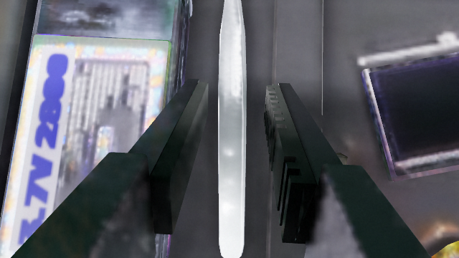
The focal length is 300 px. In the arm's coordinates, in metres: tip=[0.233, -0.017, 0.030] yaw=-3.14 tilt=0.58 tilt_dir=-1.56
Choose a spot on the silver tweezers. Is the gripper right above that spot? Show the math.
Silver tweezers: at (236, 142)
Spot straight below the gripper: (237, 118)
Gap right in the picture ≈ 0.000 m
Gap up in the picture ≈ -0.010 m
Picture right, in the arm's axes = (cos(yaw), sin(yaw)) = (cos(-3.14), sin(-3.14)) = (-1.000, -0.002)
Picture up, in the arm's axes = (-sin(yaw), cos(yaw)) = (0.002, -1.000)
Move = gap right * picture right + gap up * picture up = 0.000 * (-1.000, -0.002) + (-0.010) * (0.002, -1.000) = (0.000, 0.010) m
New position = tip + move = (0.233, -0.017) + (0.000, 0.010) = (0.233, -0.007) m
Length of the move = sqrt(0.000^2 + 0.010^2) = 0.010 m
Lined up (within 0.02 m)? 0.010 < 0.02, so yes
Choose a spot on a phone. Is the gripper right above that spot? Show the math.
Phone: at (182, 64)
Spot straight below the gripper: (237, 118)
Gap right in the picture ≈ -0.024 m
Gap up in the picture ≈ 0.020 m
Picture right, in the arm's axes = (cos(yaw), sin(yaw)) = (cos(-3.14), sin(-3.14)) = (-1.000, -0.002)
Picture up, in the arm's axes = (-sin(yaw), cos(yaw)) = (0.002, -1.000)
Move = gap right * picture right + gap up * picture up = -0.024 * (-1.000, -0.002) + 0.020 * (0.002, -1.000) = (0.024, -0.020) m
New position = tip + move = (0.233, -0.017) + (0.024, -0.020) = (0.257, -0.037) m
Length of the move = sqrt(0.024^2 + (-0.020)^2) = 0.031 m
Lined up (within 0.02 m)? 0.031 >= 0.02, so no
